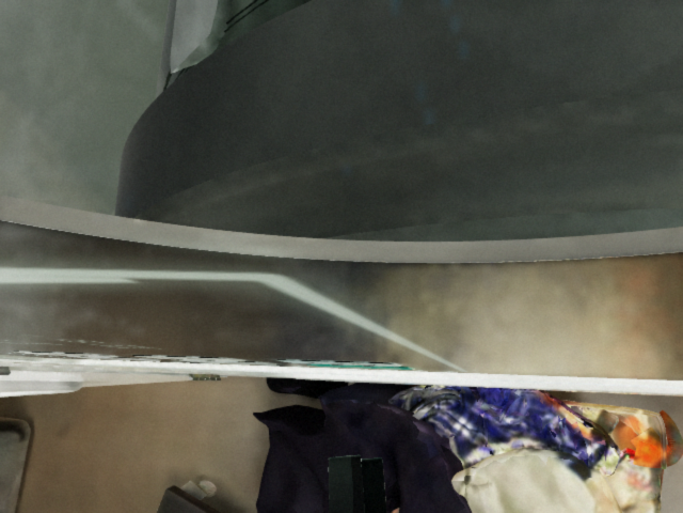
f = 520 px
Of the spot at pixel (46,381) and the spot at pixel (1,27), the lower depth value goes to the spot at pixel (1,27).
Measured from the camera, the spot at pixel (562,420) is 68.2 cm away.
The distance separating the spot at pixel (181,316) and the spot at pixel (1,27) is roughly 40.3 cm.
